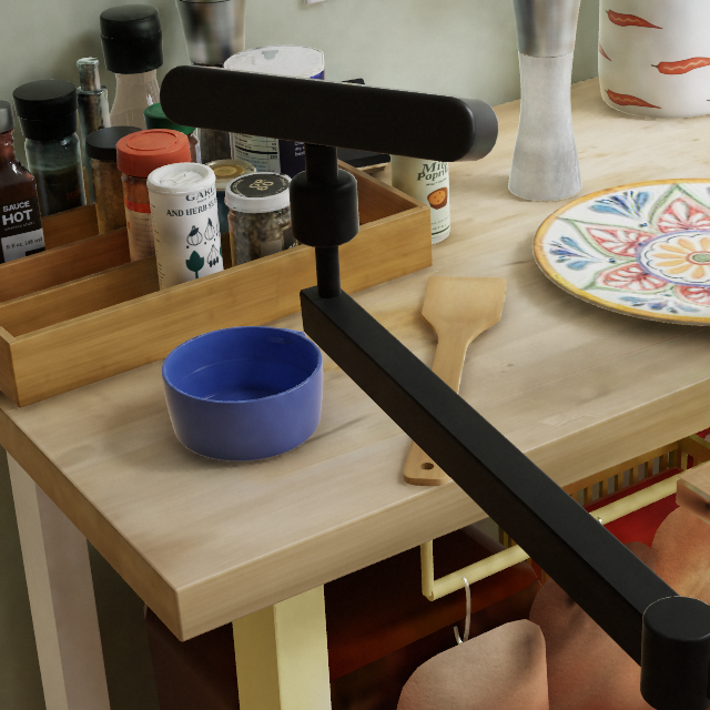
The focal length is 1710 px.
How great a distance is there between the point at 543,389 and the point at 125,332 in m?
0.301

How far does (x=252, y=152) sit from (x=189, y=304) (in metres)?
0.182

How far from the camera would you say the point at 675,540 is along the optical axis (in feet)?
4.249

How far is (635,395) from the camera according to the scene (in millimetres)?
1176

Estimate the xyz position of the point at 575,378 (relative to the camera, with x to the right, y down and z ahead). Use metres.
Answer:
(0.155, 0.017, 1.201)

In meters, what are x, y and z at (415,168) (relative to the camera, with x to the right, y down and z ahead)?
(0.049, -0.150, 1.374)

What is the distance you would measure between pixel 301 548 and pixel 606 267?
0.417 m

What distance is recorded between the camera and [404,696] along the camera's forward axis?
46.05 inches

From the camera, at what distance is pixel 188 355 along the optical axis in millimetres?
1175

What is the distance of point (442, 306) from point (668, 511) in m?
0.564

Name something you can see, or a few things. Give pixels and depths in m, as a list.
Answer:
- white spice shaker (193, 216): 1.244 m
- wooden utensil (443, 311): 1.286 m
- grinder (549, 93): 1.440 m
- blue round container (212, 373): 1.193 m

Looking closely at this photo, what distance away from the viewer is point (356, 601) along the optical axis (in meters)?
1.479

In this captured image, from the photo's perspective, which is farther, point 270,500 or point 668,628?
point 270,500

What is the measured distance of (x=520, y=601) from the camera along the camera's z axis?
1497 millimetres

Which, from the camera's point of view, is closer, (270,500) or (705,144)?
(270,500)

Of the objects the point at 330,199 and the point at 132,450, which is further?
the point at 132,450

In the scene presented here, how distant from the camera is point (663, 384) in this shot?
118.8 cm

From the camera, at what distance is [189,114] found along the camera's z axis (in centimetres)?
84.8
